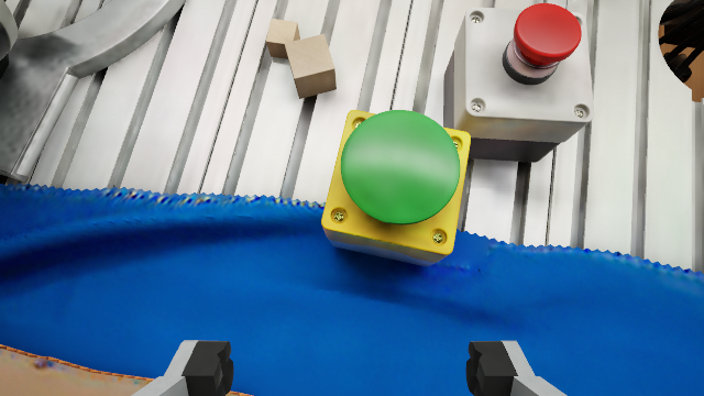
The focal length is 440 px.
depth of the wooden cube near <312, 64>
Answer: Roughly 295 mm.
Between the green button box near <377, 177> and point <301, 285>, what's closest to the camera?
Answer: The green button box near <377, 177> is closer.
How long would a straight line from the green button box near <377, 177> to point <554, 226> be?
Answer: roughly 155 mm
How far does point <508, 388> lie from the point of view of this shot?
Answer: About 127 mm from the camera.
Which is at less depth: the emergency stop button near <530, 79> or point <554, 226>?
Answer: That would be the emergency stop button near <530, 79>.
Checking: how far is point <549, 76> from my camera right now?
Answer: That's 242 mm.
Estimate depth: point <369, 380>.
Answer: Its depth is about 270 mm.
Camera distance of point <692, 224>?
Answer: I'd estimate 305 mm.
